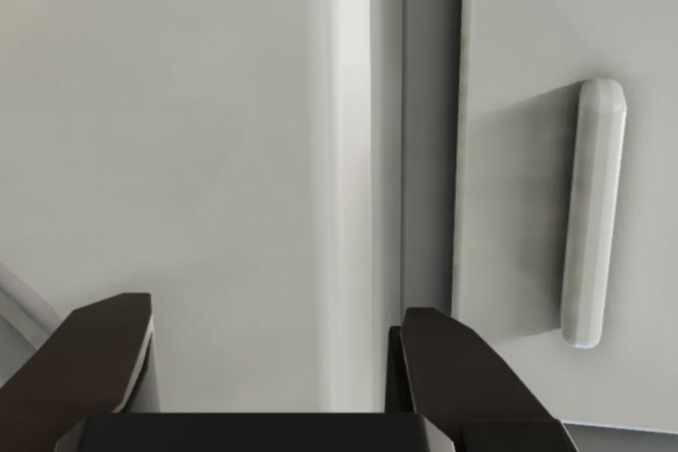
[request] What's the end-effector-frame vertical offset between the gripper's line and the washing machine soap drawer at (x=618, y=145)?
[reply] 1.7 centimetres up
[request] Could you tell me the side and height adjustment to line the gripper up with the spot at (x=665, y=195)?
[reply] 7.0 centimetres to the right; 0.4 centimetres up
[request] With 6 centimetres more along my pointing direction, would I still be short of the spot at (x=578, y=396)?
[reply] nope
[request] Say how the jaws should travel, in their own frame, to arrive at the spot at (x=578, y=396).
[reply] 6.1 centimetres to the right; 4.1 centimetres down; 3.8 centimetres forward
